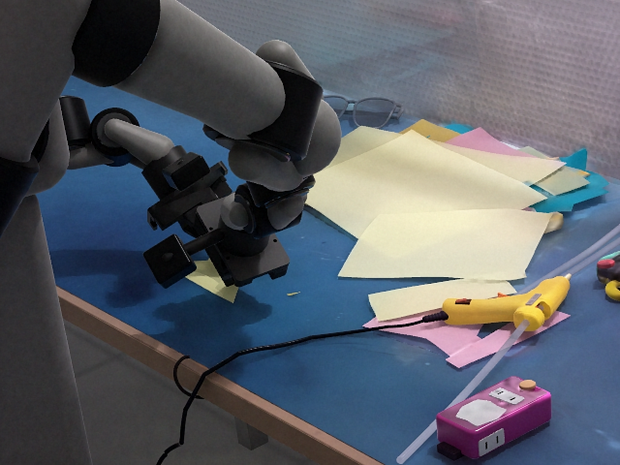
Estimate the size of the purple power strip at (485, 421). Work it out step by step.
True size: about 11.3 cm
Edges: (437, 446), (546, 391)
Size in the image = sqrt((546 - 437)^2 + (446 - 391)^2) = 122 px
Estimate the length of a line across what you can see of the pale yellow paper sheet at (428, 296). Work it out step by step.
True size: about 15.0 cm
Edges: (372, 308), (507, 281)
Size in the image = sqrt((507 - 372)^2 + (308 - 281)^2) = 138 px
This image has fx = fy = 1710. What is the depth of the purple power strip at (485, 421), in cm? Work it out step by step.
Distance = focal length * true size / size in the image = 1710 * 11.3 / 122 = 158.4 cm
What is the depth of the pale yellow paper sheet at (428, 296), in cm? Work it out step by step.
Distance = focal length * true size / size in the image = 1710 * 15.0 / 138 = 185.9 cm
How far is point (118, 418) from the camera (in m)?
3.195
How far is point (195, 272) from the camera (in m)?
1.957
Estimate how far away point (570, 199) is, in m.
1.990
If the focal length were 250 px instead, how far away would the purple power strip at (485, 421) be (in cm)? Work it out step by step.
Distance = focal length * true size / size in the image = 250 * 11.3 / 122 = 23.2 cm
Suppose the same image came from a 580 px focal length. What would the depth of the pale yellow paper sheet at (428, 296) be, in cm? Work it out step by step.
Distance = focal length * true size / size in the image = 580 * 15.0 / 138 = 63.0 cm
